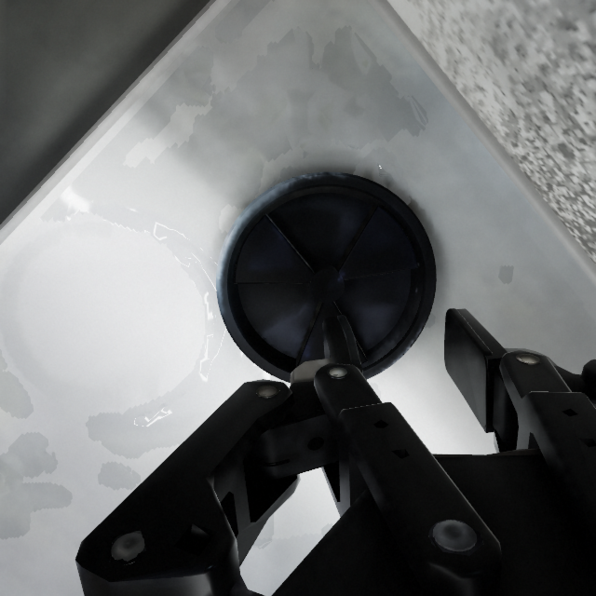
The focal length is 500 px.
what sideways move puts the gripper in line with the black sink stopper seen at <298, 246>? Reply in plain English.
From here, 32 millimeters to the left.
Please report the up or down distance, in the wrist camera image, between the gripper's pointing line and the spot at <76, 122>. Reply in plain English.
Go 69 millimeters up.
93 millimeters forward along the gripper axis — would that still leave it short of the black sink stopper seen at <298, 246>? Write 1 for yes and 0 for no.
0
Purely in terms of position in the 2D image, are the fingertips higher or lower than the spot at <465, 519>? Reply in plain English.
The fingertips are higher in the 2D image.
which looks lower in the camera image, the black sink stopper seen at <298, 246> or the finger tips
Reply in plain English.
The finger tips are lower in the camera image.
